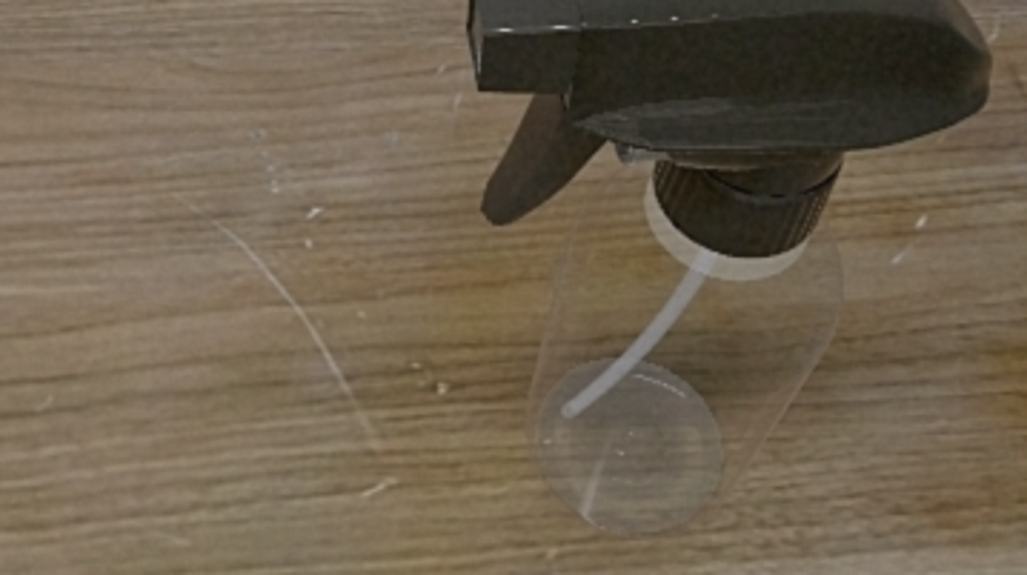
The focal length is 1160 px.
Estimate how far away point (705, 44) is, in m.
0.179
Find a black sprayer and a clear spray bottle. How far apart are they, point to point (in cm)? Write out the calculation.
Black sprayer: at (736, 92), depth ≈ 18.8 cm
Clear spray bottle: at (736, 347), depth ≈ 22.8 cm
Offset in the image plane ≈ 4.8 cm
Depth offset = 22.8 - 18.8 = 4.0 cm
Distance = √(offset in the image plane² + depth offset²) = √(4.8² + 4.0²) = 6.2 cm
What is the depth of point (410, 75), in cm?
41.0
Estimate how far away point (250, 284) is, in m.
0.360
